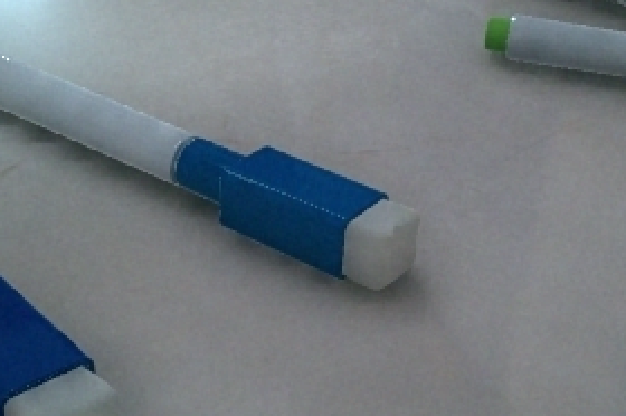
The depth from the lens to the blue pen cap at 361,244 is 16cm.
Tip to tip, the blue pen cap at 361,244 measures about 4cm.
